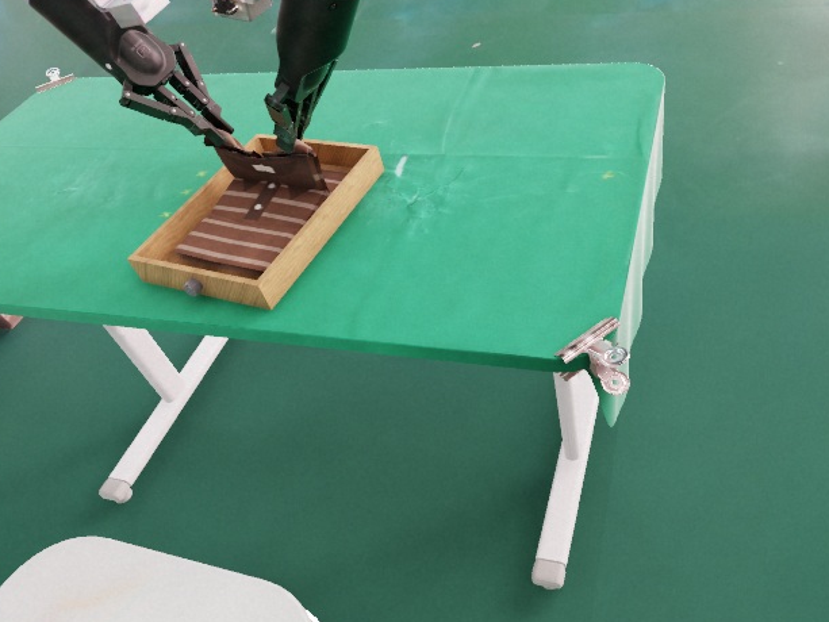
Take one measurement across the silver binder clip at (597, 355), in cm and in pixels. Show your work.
Real span ~ 7.2 cm
Endpoints: (583, 334), (624, 393)
Apparent span = sqrt((624 - 583)**2 + (393 - 334)**2) = 72 px
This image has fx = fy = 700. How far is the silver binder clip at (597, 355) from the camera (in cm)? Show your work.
Distance from the camera = focal length * real span / apparent span = 700 * 7.2 / 72 = 70.0 cm
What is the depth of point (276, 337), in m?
0.799
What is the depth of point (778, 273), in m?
1.633
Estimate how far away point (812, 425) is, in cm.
135.3
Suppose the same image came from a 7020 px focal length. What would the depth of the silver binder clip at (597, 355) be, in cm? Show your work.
Distance from the camera = focal length * real span / apparent span = 7020 * 7.2 / 72 = 702.0 cm
